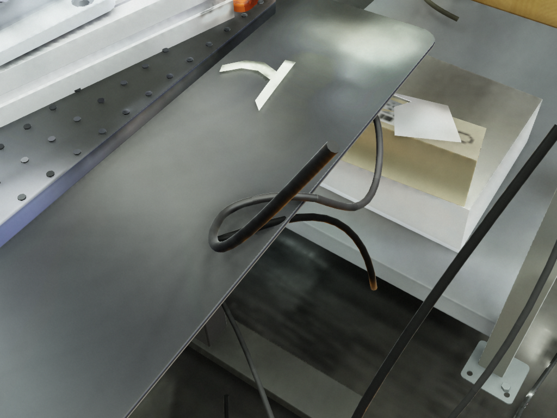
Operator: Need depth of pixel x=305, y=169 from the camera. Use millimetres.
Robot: 239
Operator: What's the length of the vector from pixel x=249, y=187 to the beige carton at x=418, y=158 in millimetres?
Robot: 663
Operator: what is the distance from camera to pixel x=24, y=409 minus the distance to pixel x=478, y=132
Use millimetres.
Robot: -692
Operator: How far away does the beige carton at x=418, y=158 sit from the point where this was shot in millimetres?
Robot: 1046
